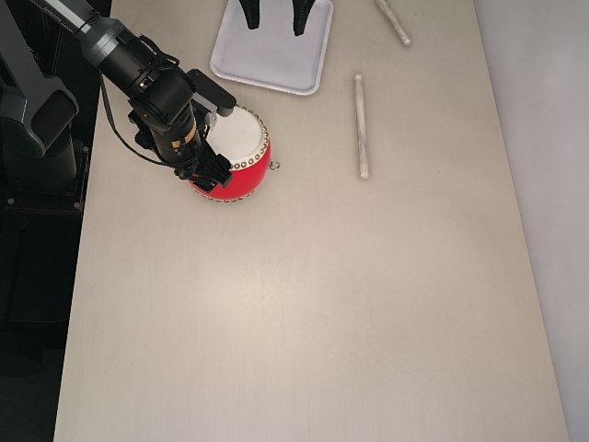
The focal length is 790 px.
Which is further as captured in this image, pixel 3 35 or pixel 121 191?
pixel 121 191

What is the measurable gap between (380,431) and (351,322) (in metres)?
0.16

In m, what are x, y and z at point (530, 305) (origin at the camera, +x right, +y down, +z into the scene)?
(0.365, 0.130, 1.219)

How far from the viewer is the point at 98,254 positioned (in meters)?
1.16

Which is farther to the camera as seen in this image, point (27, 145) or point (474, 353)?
point (474, 353)

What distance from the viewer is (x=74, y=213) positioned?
3.811 ft

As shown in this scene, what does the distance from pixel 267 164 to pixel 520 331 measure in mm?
460

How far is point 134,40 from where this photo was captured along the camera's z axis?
87.7 centimetres

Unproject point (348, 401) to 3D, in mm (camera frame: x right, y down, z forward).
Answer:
(75, 251, 1091)

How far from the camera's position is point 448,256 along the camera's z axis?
1.25 m

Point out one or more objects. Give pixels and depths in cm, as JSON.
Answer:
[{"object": "drumstick", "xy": [360, 133], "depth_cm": 133.7}]

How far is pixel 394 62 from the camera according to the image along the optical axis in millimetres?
1458

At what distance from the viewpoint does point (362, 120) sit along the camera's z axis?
4.435 ft

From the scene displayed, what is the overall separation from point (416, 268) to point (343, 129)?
0.28 meters

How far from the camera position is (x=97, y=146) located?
1259mm

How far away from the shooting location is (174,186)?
4.068 feet

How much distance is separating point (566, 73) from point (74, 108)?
0.72 metres

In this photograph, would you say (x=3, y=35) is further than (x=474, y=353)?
No
